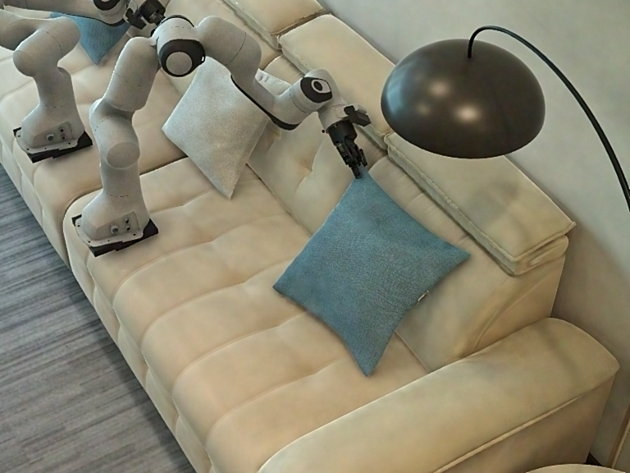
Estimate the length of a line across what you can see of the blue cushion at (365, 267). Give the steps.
Real size ~ 37.7 cm
Opposite edges: (322, 319), (410, 215)
Apparent size = sqrt((410 - 322)**2 + (319 - 215)**2) = 136 px
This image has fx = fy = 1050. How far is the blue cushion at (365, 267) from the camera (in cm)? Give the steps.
Depth = focal length * real size / apparent size = 1050 * 37.7 / 136 = 291.1 cm
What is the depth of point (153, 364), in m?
2.955
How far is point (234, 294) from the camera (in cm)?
303.3
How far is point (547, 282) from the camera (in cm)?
279.2
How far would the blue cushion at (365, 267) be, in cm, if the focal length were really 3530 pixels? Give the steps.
Depth = focal length * real size / apparent size = 3530 * 37.7 / 136 = 978.5 cm
